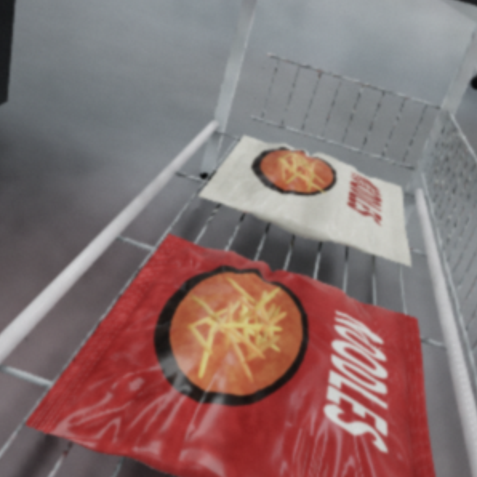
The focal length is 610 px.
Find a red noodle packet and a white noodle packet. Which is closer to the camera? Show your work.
Red noodle packet: pixel (208, 408), depth: about 26.9 cm
White noodle packet: pixel (276, 189), depth: about 52.4 cm
Depths: 26.9 < 52.4
Answer: red noodle packet
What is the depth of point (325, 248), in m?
0.688
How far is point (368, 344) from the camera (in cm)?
35.5
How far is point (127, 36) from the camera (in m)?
1.407
